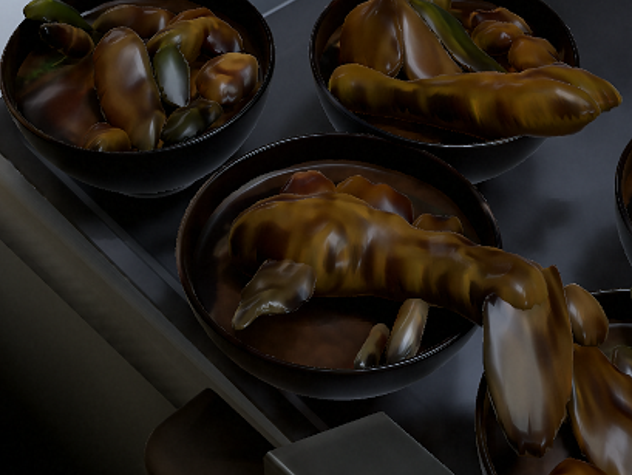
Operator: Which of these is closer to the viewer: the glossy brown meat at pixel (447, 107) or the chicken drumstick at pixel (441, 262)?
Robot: Going with the chicken drumstick.
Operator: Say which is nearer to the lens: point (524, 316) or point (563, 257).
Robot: Point (524, 316), it seems.
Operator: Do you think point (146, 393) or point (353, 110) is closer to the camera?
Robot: Pretty sure it's point (353, 110).
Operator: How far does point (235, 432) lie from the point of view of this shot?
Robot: About 0.446 metres.
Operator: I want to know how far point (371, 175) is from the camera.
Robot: It's about 0.456 metres away.
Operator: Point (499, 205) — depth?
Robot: It's 0.501 metres away.
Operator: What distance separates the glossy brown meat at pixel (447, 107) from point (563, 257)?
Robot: They're about 0.078 metres apart.
